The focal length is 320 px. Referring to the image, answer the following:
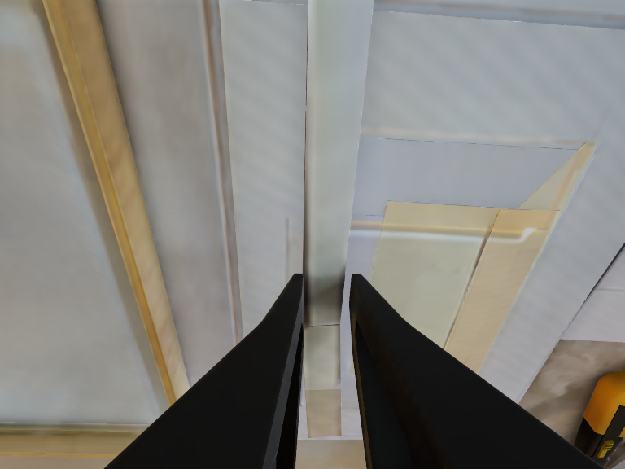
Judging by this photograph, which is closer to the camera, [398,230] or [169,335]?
[398,230]

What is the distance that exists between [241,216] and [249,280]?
38 mm

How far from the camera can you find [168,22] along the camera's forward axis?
0.367 feet

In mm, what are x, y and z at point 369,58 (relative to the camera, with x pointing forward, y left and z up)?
(117, -20, 64)

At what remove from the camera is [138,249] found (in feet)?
0.472

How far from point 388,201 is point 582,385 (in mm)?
229

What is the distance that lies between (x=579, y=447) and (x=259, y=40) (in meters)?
0.379

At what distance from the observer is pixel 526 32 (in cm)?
11.3

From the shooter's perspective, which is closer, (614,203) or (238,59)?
(238,59)

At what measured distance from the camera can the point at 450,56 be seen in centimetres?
11.7

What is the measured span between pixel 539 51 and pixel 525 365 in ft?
0.618

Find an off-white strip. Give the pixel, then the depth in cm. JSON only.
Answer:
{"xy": [338, 98], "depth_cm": 7.2}

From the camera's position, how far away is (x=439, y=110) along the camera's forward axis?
4.97 inches

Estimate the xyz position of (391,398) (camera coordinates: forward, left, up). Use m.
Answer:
(0.059, -0.014, -0.030)

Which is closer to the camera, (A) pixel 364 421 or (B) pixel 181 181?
(A) pixel 364 421

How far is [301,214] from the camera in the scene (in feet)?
0.492

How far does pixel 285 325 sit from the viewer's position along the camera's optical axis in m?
0.069

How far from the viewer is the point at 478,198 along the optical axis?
0.146 meters
